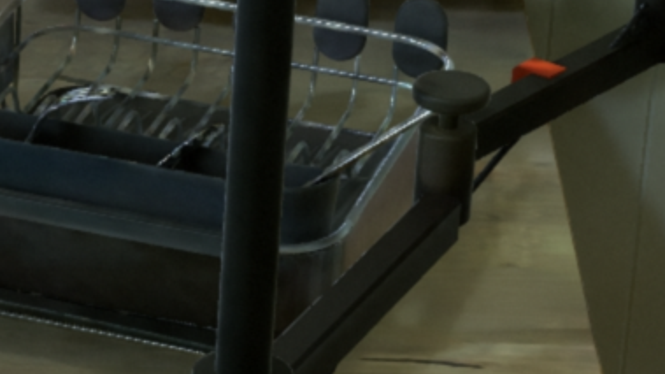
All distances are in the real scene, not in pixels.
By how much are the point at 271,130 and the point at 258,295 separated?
7.9cm

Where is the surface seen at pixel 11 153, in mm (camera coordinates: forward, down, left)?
(2334, -21, 203)

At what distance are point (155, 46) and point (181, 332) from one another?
388 millimetres

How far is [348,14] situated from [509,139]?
0.76m

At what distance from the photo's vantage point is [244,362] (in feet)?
5.34

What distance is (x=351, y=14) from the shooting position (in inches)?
104.01

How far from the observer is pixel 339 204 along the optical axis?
2.56m

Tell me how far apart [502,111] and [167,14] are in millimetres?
824

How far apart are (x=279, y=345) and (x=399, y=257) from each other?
114mm

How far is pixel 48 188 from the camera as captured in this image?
233.8 centimetres

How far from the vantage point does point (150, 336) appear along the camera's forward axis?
2343mm

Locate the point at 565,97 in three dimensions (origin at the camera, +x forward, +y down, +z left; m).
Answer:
(1.928, -0.047, -0.122)

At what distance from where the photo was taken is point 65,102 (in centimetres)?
233.4

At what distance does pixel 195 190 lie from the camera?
2.31 meters

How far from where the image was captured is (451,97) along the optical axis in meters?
1.84

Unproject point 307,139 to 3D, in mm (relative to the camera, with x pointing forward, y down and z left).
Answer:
(2666, -34, 18)

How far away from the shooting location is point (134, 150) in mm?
2365
